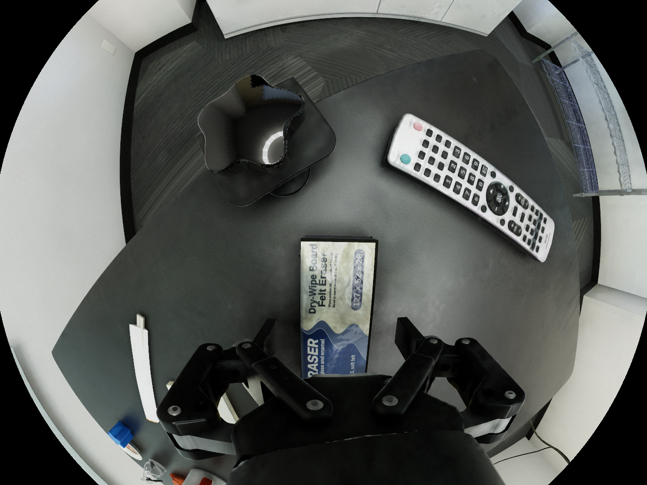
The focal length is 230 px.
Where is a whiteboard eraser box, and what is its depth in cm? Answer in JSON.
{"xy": [349, 284], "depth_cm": 14.8}
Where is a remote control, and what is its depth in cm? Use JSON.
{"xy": [463, 174], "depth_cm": 14.7}
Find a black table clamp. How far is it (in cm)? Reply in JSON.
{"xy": [282, 138], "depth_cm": 8.0}
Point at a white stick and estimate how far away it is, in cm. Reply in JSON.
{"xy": [140, 351], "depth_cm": 18.2}
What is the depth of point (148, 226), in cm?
17.5
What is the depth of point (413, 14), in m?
0.83
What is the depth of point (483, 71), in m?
0.16
